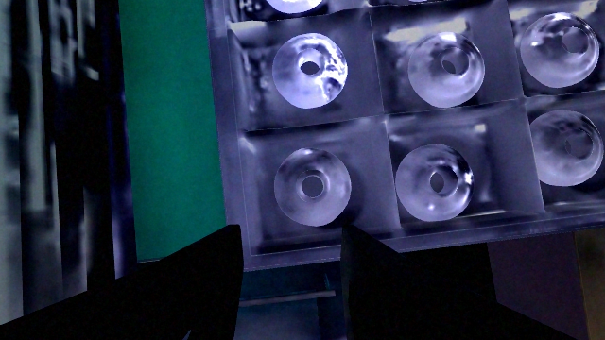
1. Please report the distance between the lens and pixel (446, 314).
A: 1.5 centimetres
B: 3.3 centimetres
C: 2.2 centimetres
B
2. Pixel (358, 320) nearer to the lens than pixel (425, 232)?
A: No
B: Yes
B
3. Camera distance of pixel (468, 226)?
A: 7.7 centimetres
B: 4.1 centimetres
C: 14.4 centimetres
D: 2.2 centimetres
C
